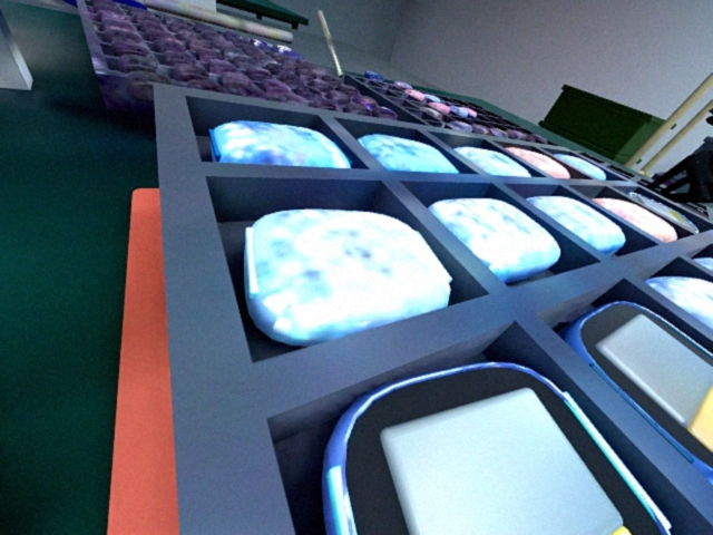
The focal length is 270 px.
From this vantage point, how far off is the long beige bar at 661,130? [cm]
94.8 centimetres.
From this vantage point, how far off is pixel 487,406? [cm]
5.2 centimetres.
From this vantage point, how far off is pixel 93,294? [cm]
14.6 centimetres.
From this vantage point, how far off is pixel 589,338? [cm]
7.8 centimetres.
